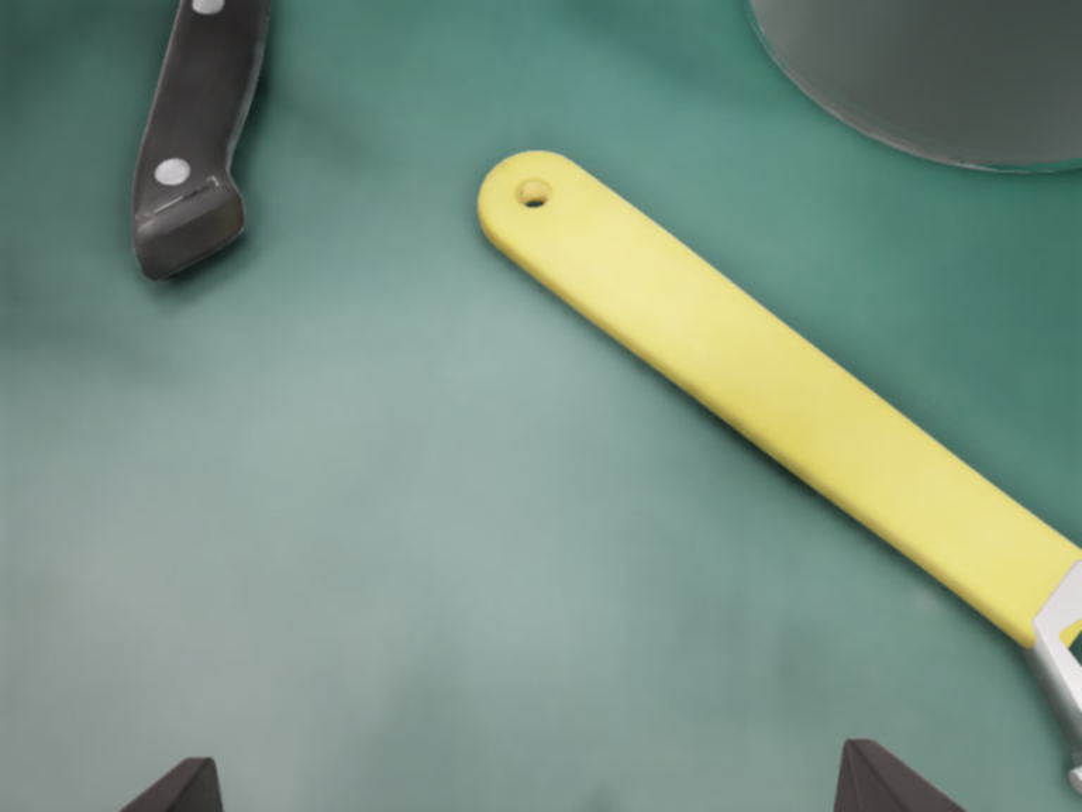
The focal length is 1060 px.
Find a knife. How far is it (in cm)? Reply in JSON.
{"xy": [181, 186], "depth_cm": 21.8}
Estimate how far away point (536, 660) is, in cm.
19.4
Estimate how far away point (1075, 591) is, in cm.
18.7
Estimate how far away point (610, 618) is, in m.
0.197
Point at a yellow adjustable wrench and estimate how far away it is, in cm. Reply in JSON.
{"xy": [1043, 578], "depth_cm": 19.0}
